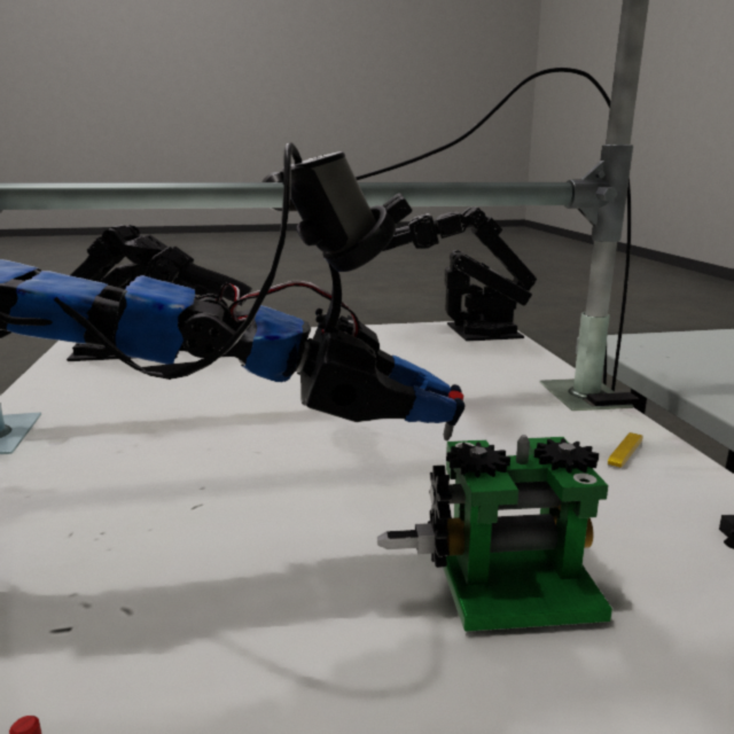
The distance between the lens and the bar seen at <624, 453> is 62.6 cm.
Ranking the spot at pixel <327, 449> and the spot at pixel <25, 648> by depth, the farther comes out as the spot at pixel <327, 449>.
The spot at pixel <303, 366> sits 39.2 cm from the camera.
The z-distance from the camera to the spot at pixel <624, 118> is 68.4 cm.
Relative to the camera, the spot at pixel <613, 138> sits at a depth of 69.4 cm.
